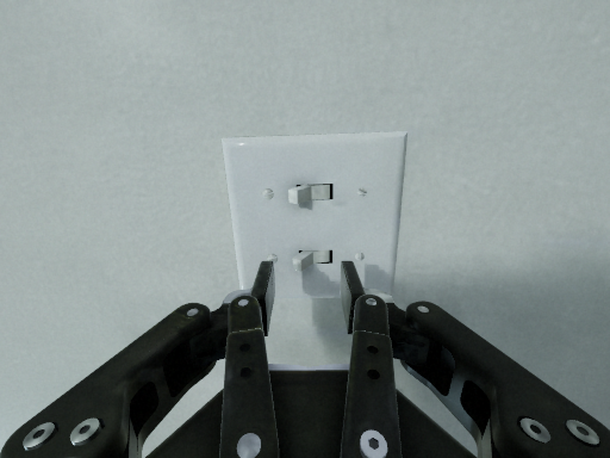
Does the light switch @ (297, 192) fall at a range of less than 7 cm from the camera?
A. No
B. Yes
A
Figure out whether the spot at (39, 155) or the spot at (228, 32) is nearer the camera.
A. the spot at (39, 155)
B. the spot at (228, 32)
B
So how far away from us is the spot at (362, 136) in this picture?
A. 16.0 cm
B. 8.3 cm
A
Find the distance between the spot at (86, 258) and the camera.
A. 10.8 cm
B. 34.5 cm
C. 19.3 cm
C
